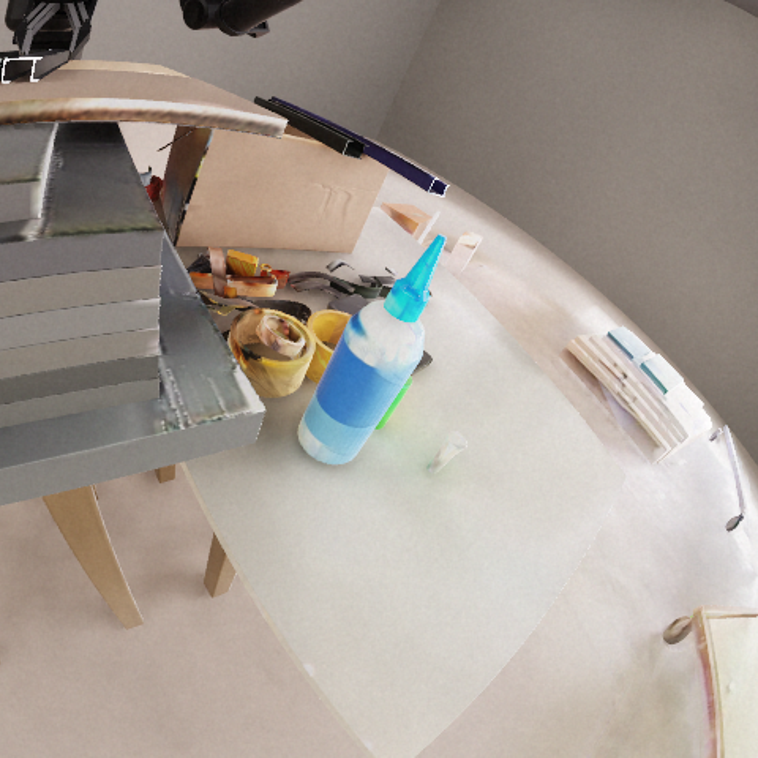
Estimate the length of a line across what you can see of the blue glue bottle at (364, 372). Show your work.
True span ≈ 5.8 cm
Opposite edges: (333, 351), (397, 394)
Span in pixels = √((397 - 333)² + (394 - 351)²) = 77 px
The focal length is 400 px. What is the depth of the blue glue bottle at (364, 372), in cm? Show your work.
Depth = focal length · true span / span in pixels = 400 · 5.8 / 77 = 30.1 cm
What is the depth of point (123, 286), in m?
0.15
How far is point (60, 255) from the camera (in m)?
0.12
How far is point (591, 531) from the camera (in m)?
0.40
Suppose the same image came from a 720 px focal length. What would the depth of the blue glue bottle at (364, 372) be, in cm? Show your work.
Depth = focal length · true span / span in pixels = 720 · 5.8 / 77 = 54.2 cm
